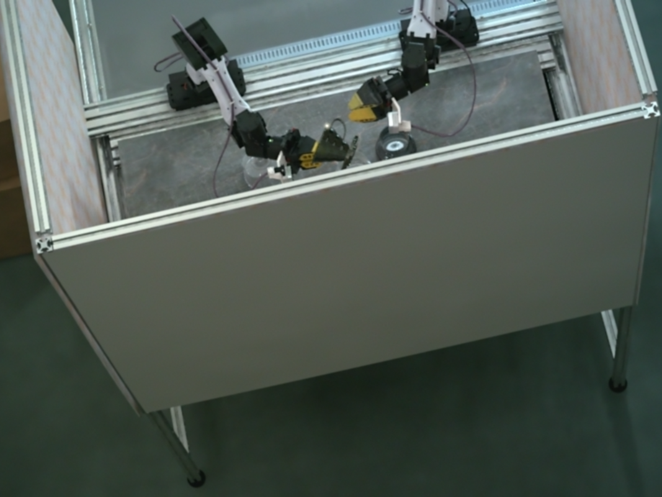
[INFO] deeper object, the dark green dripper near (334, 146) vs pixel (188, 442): Pixel (188, 442).
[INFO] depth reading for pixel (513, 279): 429 cm.
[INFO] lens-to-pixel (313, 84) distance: 488 cm.
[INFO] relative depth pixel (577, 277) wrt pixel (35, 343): -116 cm.
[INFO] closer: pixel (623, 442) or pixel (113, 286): Pixel (113, 286).
